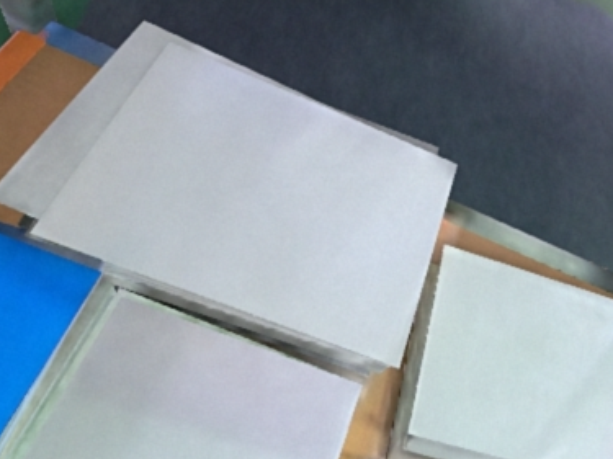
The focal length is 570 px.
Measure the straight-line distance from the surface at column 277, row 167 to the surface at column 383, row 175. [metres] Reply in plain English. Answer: Around 0.118 m.
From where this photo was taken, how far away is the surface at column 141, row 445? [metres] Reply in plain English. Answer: About 0.543 m from the camera.
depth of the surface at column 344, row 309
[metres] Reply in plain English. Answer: It's roughly 0.569 m from the lens.
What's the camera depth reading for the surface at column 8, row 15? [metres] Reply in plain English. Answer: It's roughly 0.810 m from the lens.
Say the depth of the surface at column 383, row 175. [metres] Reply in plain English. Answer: Depth: 0.634 m.
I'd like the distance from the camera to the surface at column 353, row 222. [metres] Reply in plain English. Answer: That's 0.606 m.
